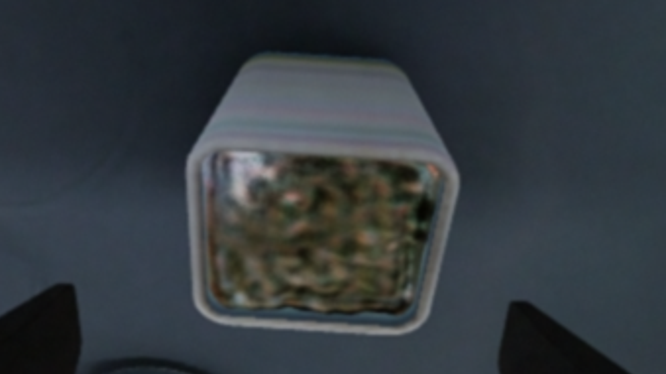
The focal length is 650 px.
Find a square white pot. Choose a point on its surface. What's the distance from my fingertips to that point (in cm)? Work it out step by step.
Where the fingertips would meet: at (291, 321), depth ≈ 11.1 cm
Square white pot: at (289, 195), depth ≈ 12.4 cm
Ahead = object depth - fingertip depth = 12.4 - 11.1 = 1.3 cm
Right of the fingertips ≈ -0.1 cm
Down from the fingertips ≈ -2.0 cm
Straight-line distance = sqrt(ahead^2 + right^2 + down^2) = sqrt(1.3^2 + (-0.1)^2 + (-2.0)^2) = 2.4 cm
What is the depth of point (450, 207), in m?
0.12
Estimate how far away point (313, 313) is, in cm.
14.1
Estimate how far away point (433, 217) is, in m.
0.12
